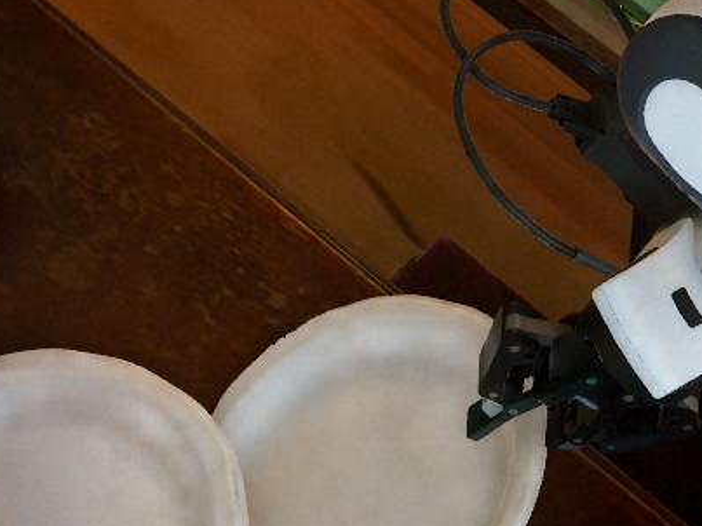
range to point (607, 514): 1.66 m.
camera-to-point (253, 488) distance: 1.67 m.
depth reading for point (295, 364): 1.68 m.
Distance (point (91, 242), point (295, 364)): 0.17 m.
measured distance point (607, 514) to point (35, 481): 0.34 m.
point (75, 255) depth value: 1.75 m.
point (260, 270) depth from viewpoint: 1.74 m.
